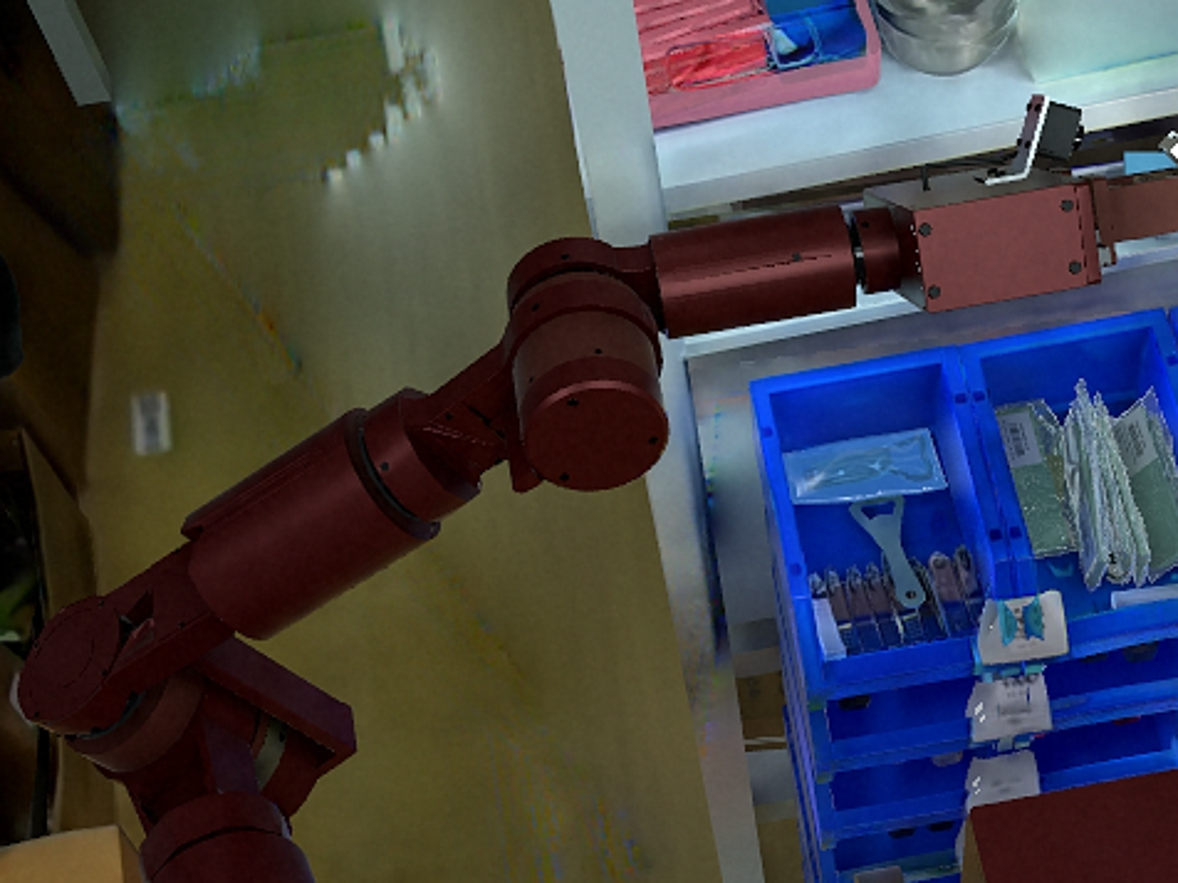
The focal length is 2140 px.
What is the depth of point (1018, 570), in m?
1.168
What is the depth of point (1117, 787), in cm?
71.1
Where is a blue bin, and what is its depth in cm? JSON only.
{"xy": [1104, 367], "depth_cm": 126.1}
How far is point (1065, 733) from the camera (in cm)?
142.3
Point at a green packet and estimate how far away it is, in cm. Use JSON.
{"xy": [1082, 483], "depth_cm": 123.3}
